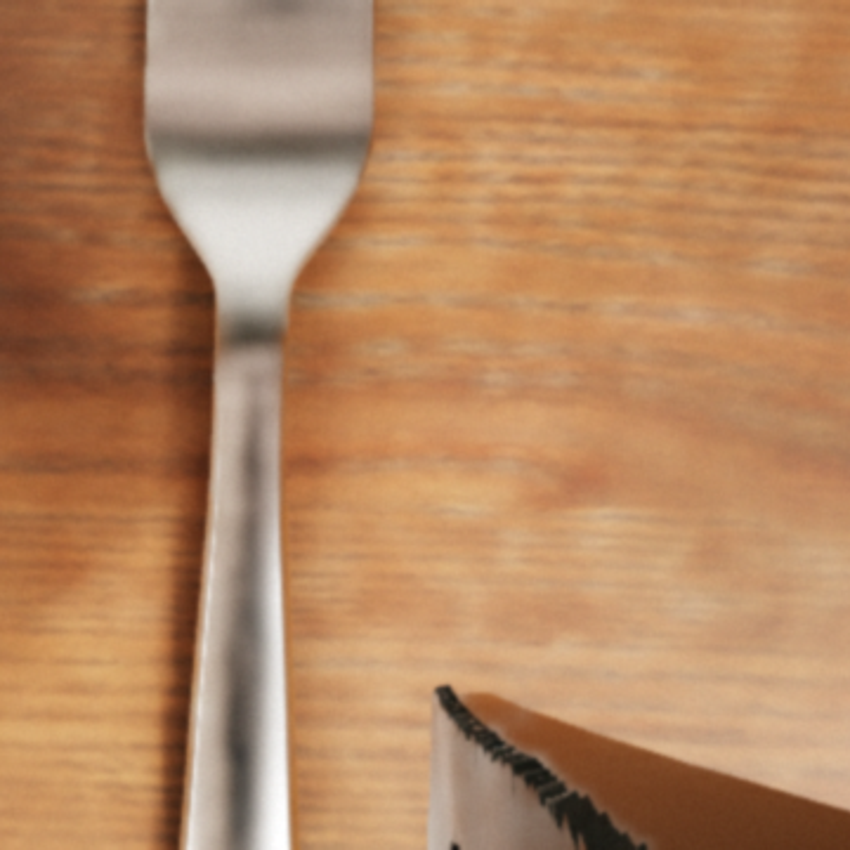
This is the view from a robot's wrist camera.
Q: Please find the distance between the silver fork and the gripper's fingertips.
A: approx. 0.083 m
Q: How far across, left or right, is pixel 48,678 from the jaws?
A: left: 0.017 m
Q: How far ahead along the tool axis is pixel 48,678 from the TCP?
A: approx. 0.046 m
Q: How far must the end effector move forward until its tips are level with pixel 138,603?
A: approx. 0.049 m
Q: how far is pixel 138,603 off the gripper centerline, left or right?
A: left: 0.007 m
